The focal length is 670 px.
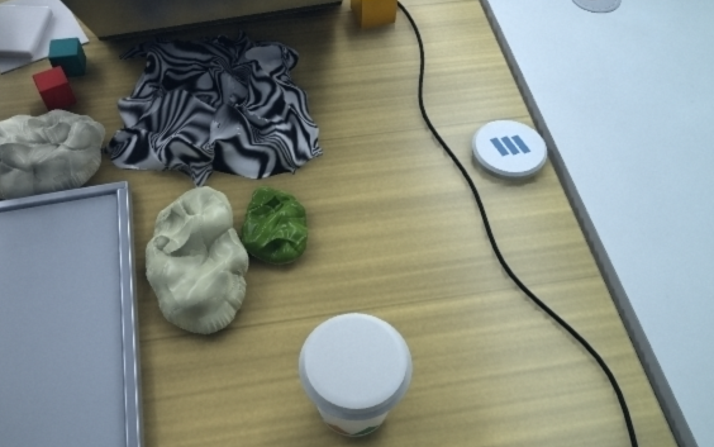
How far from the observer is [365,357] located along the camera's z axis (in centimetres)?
45.9

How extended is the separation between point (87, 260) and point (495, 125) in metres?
0.409

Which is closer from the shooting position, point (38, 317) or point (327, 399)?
point (327, 399)

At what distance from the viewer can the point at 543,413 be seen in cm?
52.4

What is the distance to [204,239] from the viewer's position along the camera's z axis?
22.17 inches

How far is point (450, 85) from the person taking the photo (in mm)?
730

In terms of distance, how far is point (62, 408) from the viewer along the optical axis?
0.504m

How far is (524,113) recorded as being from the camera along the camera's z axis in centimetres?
70.9

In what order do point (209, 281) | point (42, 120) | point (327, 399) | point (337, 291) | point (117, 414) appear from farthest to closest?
1. point (42, 120)
2. point (337, 291)
3. point (209, 281)
4. point (117, 414)
5. point (327, 399)

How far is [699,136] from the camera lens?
2.276 feet

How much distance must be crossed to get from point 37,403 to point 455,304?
1.121 ft

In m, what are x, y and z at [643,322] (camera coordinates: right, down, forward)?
(0.242, 0.083, 0.570)

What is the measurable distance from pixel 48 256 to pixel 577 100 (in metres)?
0.547

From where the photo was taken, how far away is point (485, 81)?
28.93 inches

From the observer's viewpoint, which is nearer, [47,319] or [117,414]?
[117,414]

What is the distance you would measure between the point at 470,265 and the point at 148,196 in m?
0.307

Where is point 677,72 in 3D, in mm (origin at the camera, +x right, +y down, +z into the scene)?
(354, -166, 748)
